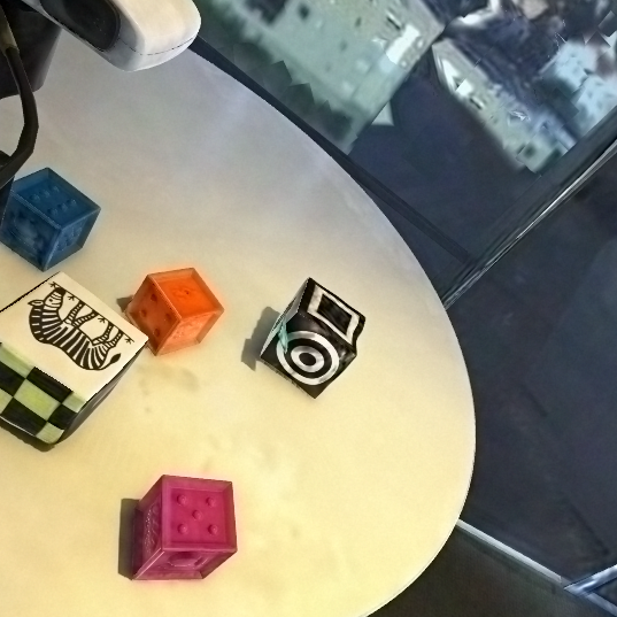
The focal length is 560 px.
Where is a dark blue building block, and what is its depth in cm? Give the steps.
Pixel: (41, 232)
Edge pixels: (18, 253), (70, 184)
Size in the image = sqrt((70 - 18)**2 + (253 - 184)**2) = 86 px
Real size ~ 7.6 cm
Depth = focal length * real size / size in the image = 560 * 7.6 / 86 = 49.5 cm
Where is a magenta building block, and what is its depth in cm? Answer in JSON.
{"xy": [186, 538], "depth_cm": 37.7}
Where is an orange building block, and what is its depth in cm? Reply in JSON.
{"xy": [189, 299], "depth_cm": 51.0}
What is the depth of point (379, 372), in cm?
72.5
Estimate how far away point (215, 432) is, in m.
0.51
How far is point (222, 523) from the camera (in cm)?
40.0
